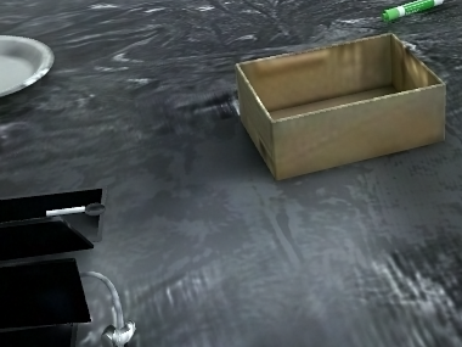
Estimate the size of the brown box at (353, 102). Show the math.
Actual span: about 26.8 cm
Opposite edges: (243, 124), (445, 84)
Span in the image = sqrt((445 - 243)^2 + (124 - 84)^2) = 206 px
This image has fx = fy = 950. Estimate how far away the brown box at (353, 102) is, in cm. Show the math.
Distance from the camera = focal length * actual span / span in the image = 950 * 26.8 / 206 = 123.6 cm
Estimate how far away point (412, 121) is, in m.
1.191
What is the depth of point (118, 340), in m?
0.884
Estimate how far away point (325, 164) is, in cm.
117.5
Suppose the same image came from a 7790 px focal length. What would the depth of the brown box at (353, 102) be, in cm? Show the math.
Distance from the camera = focal length * actual span / span in the image = 7790 * 26.8 / 206 = 1013.5 cm
